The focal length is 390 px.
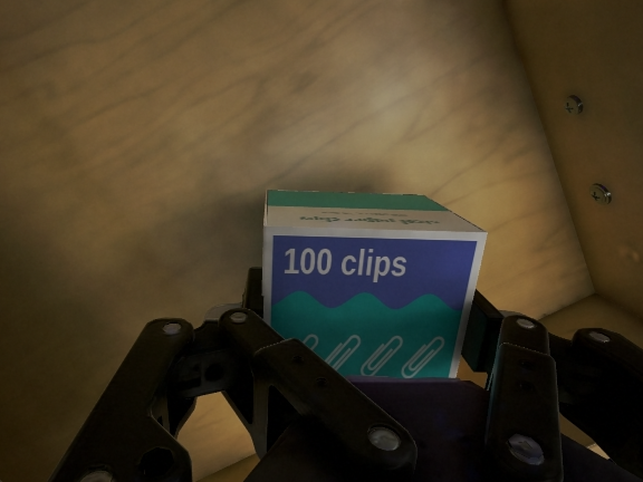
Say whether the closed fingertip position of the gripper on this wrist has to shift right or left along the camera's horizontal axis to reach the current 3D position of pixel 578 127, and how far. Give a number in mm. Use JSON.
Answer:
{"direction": "right", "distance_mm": 109}

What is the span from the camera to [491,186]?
0.230m

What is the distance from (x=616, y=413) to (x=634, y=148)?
4.41 inches

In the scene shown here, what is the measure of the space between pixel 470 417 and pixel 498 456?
16mm

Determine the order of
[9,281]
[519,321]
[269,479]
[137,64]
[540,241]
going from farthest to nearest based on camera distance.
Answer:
1. [540,241]
2. [9,281]
3. [137,64]
4. [519,321]
5. [269,479]

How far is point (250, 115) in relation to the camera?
0.198 meters

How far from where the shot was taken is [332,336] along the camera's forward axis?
0.140 meters

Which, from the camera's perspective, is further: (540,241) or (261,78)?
(540,241)

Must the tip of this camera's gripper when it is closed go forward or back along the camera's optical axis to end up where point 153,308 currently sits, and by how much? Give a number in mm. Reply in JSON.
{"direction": "forward", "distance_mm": 52}

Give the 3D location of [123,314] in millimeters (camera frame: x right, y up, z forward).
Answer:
(-119, -44, 224)

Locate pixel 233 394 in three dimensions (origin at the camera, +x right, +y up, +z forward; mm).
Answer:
(-26, -46, 114)

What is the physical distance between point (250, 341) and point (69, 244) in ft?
0.532

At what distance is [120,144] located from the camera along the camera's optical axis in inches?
7.59

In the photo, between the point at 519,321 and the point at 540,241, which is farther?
the point at 540,241

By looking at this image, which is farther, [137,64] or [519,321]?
[137,64]

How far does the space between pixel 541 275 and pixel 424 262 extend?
0.155 meters

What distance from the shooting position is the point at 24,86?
178 mm

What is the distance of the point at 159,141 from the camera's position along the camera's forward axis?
0.195 meters

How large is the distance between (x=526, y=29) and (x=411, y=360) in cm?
16.4

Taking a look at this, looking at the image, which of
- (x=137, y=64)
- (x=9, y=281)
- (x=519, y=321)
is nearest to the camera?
(x=519, y=321)

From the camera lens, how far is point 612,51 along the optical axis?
160mm

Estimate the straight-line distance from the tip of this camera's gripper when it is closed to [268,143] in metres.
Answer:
0.085

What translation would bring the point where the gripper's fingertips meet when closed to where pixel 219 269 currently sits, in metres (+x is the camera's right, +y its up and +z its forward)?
(-0.071, 0.001, 0.050)

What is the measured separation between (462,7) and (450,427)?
19.3cm

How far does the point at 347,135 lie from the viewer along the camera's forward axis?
209mm

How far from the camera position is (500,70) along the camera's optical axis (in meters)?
0.209

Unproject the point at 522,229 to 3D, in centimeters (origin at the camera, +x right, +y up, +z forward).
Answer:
(11.6, 0.7, 24.1)
